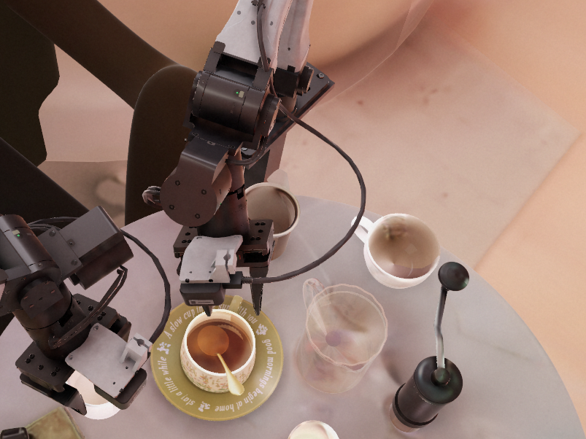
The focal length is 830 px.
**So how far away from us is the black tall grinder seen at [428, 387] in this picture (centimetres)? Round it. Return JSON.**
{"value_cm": 93}

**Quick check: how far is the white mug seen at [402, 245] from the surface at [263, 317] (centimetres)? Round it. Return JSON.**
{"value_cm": 23}

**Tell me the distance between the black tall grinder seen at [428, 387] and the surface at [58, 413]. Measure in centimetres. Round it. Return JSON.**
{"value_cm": 44}

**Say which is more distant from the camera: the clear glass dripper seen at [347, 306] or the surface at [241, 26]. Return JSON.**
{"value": "clear glass dripper seen at [347, 306]"}

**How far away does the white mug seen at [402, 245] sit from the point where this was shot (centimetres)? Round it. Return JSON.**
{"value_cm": 118}

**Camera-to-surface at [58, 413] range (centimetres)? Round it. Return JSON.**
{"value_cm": 100}

